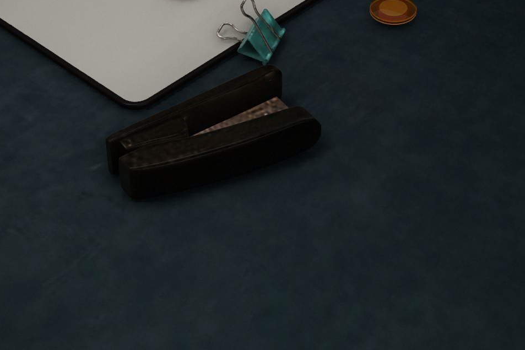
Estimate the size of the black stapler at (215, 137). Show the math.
Physical size: about 10.9 cm
Endpoints: (120, 180), (287, 106)
Size in pixels = sqrt((287 - 120)^2 + (180 - 106)^2) = 183 px
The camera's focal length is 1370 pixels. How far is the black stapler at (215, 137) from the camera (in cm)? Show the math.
Depth = focal length * physical size / size in pixels = 1370 * 10.9 / 183 = 81.6 cm
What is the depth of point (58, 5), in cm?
90.8
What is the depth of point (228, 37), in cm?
86.9
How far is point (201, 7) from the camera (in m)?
0.900
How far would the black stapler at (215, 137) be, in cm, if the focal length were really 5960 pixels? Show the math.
Depth = focal length * physical size / size in pixels = 5960 * 10.9 / 183 = 355.0 cm
